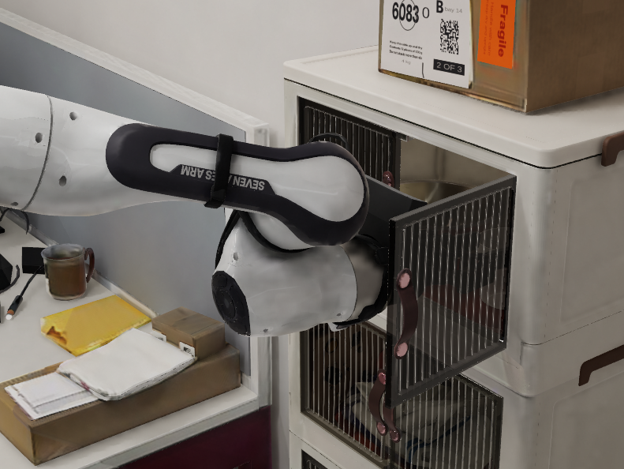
- quick q: the brown mug at pixel column 63, row 268 farther from cam than the long carton at pixel column 117, row 418? Write 1 for yes and 0 for no.
- 1
- Depth to the small carton at pixel column 192, row 337, please.
- 2.25 meters
- Looking at this photo, what's the depth of the spot at pixel column 471, row 374?
- 1.34 meters
- Check whether the folded white bag at pixel column 108, row 380 lies at a greater depth than the spot at pixel column 233, row 180. Write 1 for yes and 0 for no.
- 1
- Where along the depth axis is the spot at pixel column 5, row 131, counting from the camera?
- 1.02 meters
